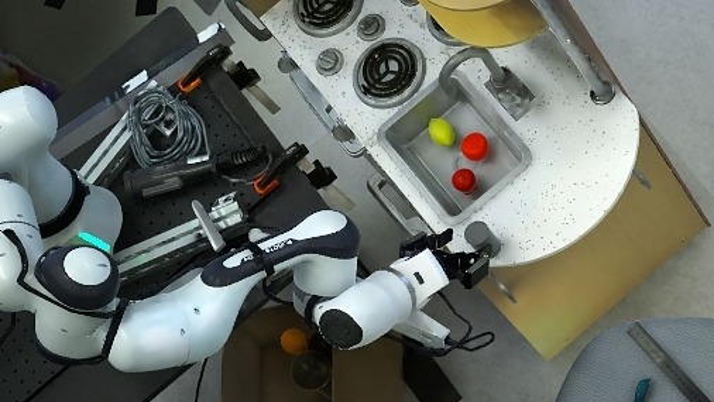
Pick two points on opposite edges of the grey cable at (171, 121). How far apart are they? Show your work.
Physical size ≈ 12.4 cm
Edge pixels: (128, 132), (200, 115)
Size in pixels = √((200 − 128)² + (132 − 115)²) = 74 px
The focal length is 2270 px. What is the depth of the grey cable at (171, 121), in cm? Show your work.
Depth = focal length × physical size ÷ size in pixels = 2270 × 12.4 ÷ 74 = 380.4 cm
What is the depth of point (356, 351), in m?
4.236
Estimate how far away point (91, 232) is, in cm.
368.8
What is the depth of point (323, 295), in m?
3.465
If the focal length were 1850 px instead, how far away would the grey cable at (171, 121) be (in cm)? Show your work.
Depth = focal length × physical size ÷ size in pixels = 1850 × 12.4 ÷ 74 = 310.0 cm
